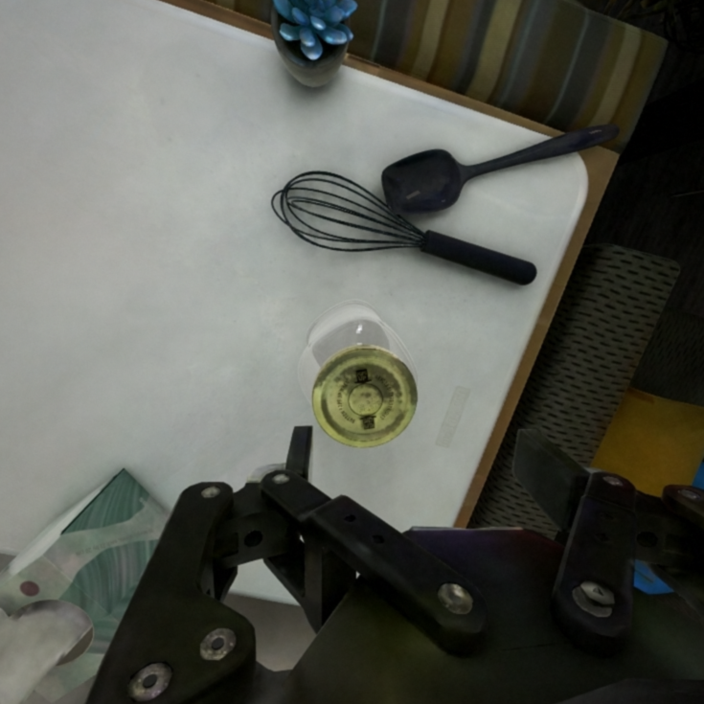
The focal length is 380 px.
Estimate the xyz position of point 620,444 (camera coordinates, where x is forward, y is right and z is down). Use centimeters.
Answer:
(58.8, 41.7, 14.5)

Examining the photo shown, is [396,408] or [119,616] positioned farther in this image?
[119,616]

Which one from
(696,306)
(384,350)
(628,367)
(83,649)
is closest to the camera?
(384,350)

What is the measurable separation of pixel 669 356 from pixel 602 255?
1.200 feet

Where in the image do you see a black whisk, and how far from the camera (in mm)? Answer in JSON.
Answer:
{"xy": [436, 245], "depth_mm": 356}

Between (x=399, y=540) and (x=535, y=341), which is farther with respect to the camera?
(x=535, y=341)

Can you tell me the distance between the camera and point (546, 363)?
0.496 meters

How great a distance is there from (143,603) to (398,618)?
0.047m

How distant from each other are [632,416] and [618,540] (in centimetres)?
63.4

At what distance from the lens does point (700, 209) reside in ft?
3.533

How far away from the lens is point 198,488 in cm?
10.2

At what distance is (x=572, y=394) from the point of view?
49.1cm

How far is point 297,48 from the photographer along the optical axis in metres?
0.294

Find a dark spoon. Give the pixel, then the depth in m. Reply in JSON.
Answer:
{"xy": [407, 177], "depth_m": 0.355}

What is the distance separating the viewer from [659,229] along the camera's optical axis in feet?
3.553

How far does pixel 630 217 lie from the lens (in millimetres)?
1070

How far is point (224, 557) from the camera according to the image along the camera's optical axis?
100mm

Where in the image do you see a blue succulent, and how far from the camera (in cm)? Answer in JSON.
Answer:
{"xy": [322, 40], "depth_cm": 29.3}

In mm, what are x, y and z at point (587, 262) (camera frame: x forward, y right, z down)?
(473, 293, -110)

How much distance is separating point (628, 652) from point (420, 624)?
0.035 m

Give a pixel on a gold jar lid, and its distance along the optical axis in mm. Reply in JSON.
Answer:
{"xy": [346, 408], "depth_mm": 233}
